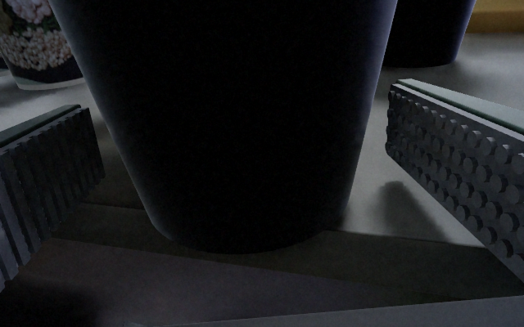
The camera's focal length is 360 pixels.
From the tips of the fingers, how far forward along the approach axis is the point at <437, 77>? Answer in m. 0.093 meters.
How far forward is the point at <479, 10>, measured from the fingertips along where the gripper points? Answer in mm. 224 millimeters.
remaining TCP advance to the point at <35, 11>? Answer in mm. 127 millimeters.
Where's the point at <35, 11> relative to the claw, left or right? Left.
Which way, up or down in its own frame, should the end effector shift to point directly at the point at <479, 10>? Up.
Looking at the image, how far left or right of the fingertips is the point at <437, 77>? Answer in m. Right: 0.114 meters.
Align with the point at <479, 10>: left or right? Right.
